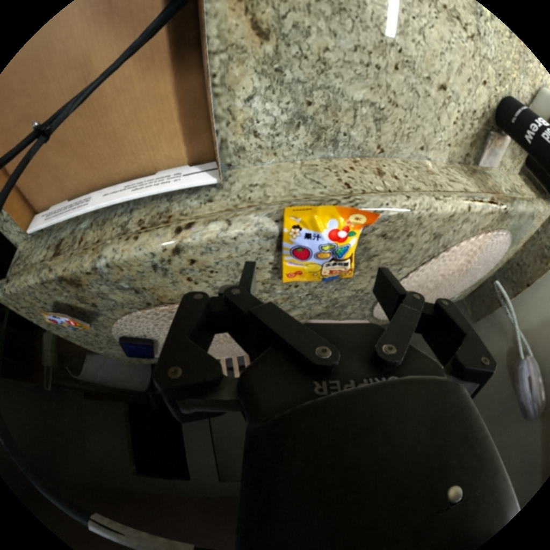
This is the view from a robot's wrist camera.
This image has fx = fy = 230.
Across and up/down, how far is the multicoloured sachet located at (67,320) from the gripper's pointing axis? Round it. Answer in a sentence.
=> It's 35cm left and 10cm down.
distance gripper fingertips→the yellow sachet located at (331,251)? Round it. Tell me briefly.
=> Looks like 6cm.
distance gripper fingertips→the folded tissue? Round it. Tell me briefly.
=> Looks like 44cm.
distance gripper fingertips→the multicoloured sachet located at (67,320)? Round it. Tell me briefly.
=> Looks like 36cm.
